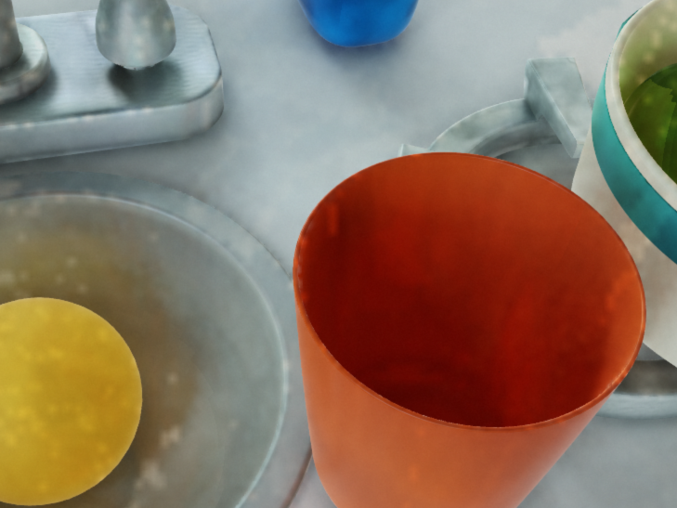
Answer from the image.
Distance of the orange cup at <450, 321> from camera < 100mm?
A. Yes
B. No
=> B.
Is the distance from the camera to the spot at <131, 218> smaller than the distance from the camera to the spot at <71, 436>?
A. No
B. Yes
=> A.
how far the orange cup at <450, 321> from the spot at <131, 218>
A. 180mm
B. 122mm
C. 266mm
D. 82mm
=> B.
Please estimate how far the spot at <227, 175> lies from the spot at <71, 436>.
A. 32mm
B. 106mm
C. 59mm
=> B.
I need to know which of the spot at <294, 338> and the spot at <505, 222> is farther from the camera.
A. the spot at <294, 338>
B. the spot at <505, 222>
=> A.
Please report the distance between the lens and the spot at <526, 342>.
A. 272mm
B. 543mm
=> A.
What's the distance from my viewpoint to the spot at <227, 175>?
A. 350mm
B. 663mm
=> A.
what depth is the spot at <165, 113> at
A. 167mm
B. 349mm
C. 241mm
D. 116mm
=> B.
